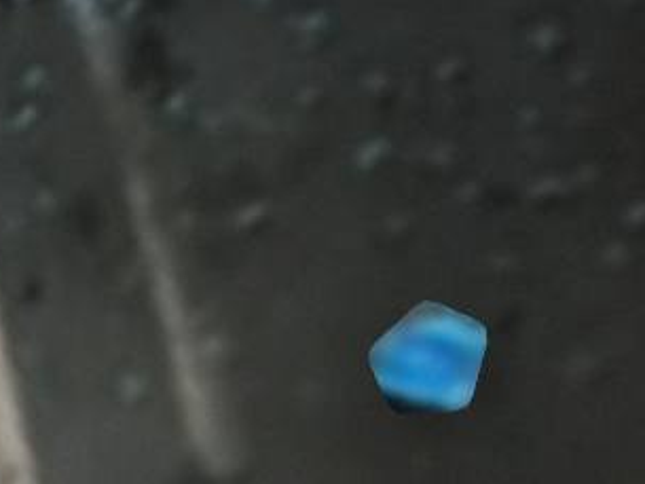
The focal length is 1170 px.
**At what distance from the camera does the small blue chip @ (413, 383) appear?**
0.174 metres

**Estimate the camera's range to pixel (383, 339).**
0.178 metres

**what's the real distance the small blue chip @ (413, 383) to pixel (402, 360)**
0.004 metres

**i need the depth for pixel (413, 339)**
0.177 metres

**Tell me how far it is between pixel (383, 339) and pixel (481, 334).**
0.014 metres

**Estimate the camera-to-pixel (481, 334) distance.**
0.175 metres

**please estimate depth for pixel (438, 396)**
0.173 metres

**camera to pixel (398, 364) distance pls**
0.176 metres

